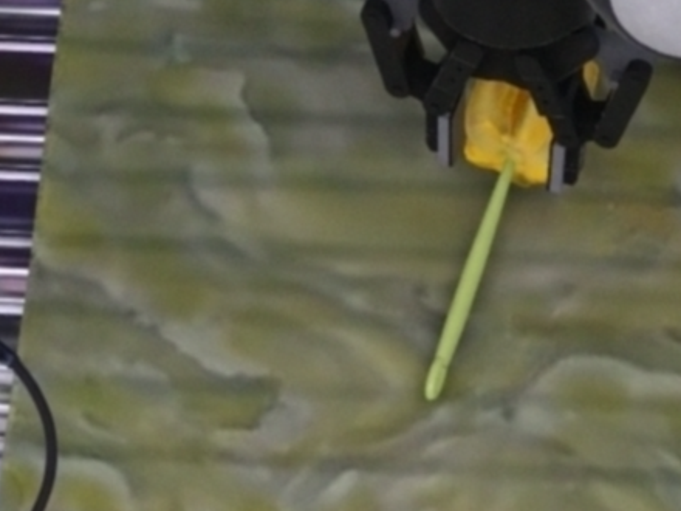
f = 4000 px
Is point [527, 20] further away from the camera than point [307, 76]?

No

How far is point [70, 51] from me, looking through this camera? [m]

Approx. 2.02 m

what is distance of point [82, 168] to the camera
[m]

Approx. 1.98 m

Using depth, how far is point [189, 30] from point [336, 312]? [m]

Approx. 0.19 m

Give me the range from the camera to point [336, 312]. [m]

Approx. 1.92 m

